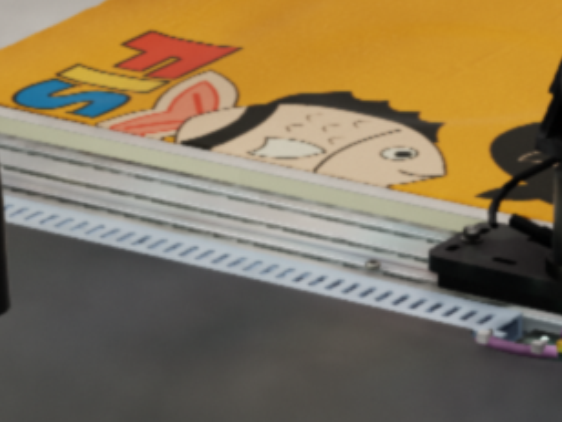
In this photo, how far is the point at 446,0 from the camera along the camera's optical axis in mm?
2904

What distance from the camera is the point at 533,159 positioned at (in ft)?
8.54

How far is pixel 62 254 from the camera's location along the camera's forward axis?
2453mm

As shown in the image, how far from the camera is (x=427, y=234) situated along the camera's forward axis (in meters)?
2.49

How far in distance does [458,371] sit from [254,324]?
0.13m

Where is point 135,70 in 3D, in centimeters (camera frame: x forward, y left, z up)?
(277.1, 9.4, 9.1)

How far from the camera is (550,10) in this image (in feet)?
9.46

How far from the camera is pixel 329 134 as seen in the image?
2647mm

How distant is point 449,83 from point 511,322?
40.1 cm

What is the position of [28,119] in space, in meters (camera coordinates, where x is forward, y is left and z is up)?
(2.684, 0.159, 0.057)

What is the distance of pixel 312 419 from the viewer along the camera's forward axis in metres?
2.23

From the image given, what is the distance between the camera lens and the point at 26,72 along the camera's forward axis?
2.76 meters

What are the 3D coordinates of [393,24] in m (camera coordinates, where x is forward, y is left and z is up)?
(2.855, -0.075, 0.124)

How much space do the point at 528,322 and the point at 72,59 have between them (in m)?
0.52

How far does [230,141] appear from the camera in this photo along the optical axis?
263.5 centimetres
